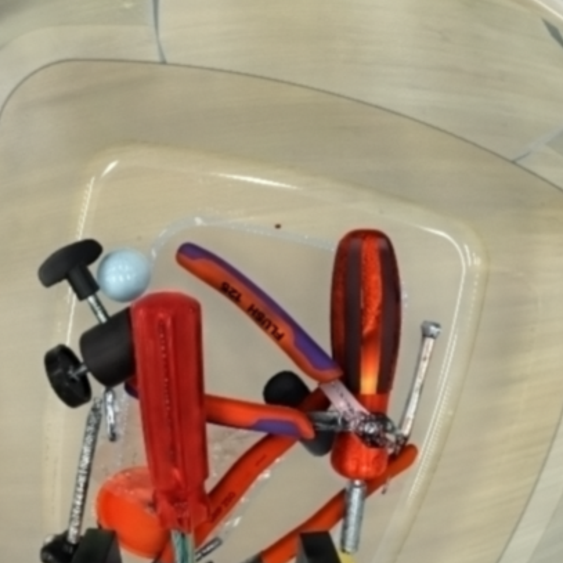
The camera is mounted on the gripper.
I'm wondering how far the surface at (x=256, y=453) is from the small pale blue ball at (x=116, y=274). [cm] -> About 10.1 centimetres apart.
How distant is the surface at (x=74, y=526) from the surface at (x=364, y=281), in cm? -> The distance is about 18.7 centimetres.
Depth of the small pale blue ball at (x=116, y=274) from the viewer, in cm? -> Maybe 16.1 centimetres.
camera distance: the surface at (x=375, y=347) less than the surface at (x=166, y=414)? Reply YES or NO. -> NO.
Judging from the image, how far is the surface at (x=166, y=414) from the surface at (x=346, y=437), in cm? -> Around 8.2 centimetres.
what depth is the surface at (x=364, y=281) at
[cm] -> Depth: 17.0 centimetres.
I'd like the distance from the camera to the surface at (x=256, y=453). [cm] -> Looks like 17.8 centimetres.
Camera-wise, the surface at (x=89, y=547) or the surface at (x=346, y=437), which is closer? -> I'd say the surface at (x=89, y=547).
